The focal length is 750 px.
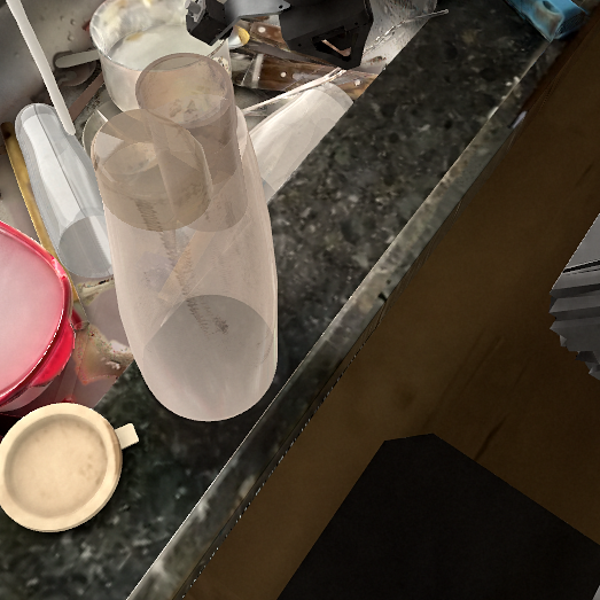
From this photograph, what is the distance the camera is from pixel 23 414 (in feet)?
1.99

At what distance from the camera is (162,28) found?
74.4cm

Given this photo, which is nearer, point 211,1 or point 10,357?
point 10,357

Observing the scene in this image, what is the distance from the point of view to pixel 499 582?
122.1 centimetres

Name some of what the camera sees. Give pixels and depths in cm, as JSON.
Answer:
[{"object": "round beige disc", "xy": [60, 439], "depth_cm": 47.0}, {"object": "translucent bottle", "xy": [194, 174], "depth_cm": 28.0}]

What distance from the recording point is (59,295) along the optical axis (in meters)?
0.56

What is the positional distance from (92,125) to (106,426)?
36.2cm

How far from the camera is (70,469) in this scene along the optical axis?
18.20 inches

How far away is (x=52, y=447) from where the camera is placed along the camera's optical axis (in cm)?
46.8

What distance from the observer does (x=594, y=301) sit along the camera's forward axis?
14.8 centimetres

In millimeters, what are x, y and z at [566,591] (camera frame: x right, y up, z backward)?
(425, -465, -1216)

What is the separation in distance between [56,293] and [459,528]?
2.996 feet

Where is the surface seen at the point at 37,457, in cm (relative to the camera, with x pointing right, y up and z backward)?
(-16.3, -9.8, -46.5)

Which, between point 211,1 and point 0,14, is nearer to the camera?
point 211,1

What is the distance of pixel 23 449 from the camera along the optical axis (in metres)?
0.47

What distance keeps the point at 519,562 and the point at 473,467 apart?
16.4 cm

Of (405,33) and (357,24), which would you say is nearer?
(357,24)

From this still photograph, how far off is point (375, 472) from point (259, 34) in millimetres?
792
